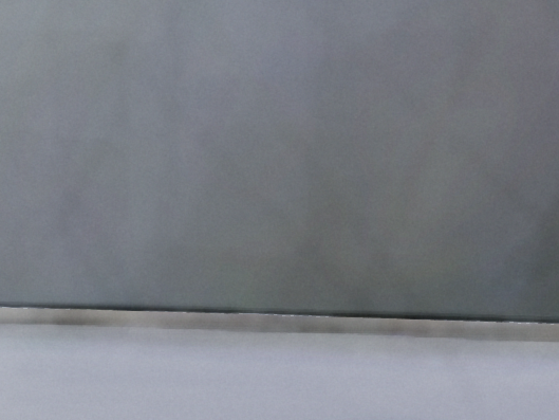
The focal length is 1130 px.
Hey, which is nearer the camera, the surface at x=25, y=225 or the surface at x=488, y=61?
surface at x=488, y=61
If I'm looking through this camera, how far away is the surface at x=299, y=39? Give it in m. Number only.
0.411
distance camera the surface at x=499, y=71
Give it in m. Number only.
0.385
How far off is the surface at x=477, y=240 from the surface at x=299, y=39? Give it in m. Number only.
0.097
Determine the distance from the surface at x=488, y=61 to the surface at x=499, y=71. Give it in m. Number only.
0.005
